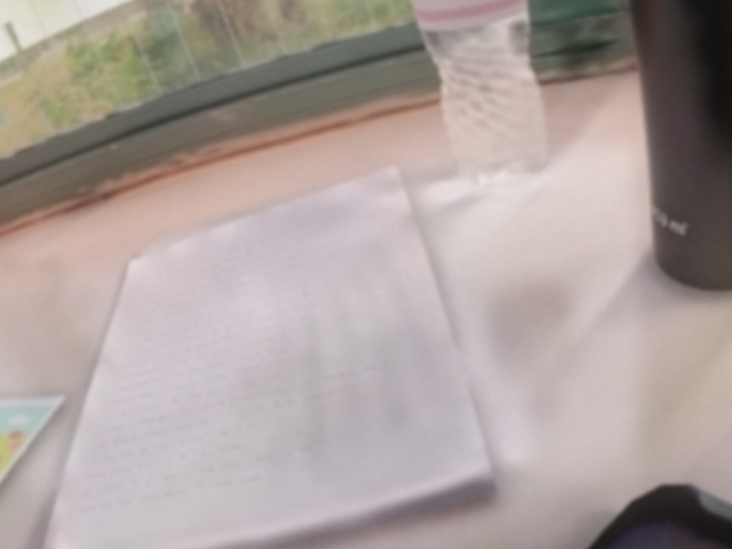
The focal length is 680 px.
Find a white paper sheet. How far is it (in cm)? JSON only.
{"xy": [353, 390], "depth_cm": 30.4}
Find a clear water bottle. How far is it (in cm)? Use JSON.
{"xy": [489, 41], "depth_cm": 34.5}
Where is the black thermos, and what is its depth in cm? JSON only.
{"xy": [693, 109], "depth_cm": 23.1}
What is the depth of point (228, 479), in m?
0.284
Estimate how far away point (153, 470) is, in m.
0.304
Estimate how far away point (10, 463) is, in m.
0.348
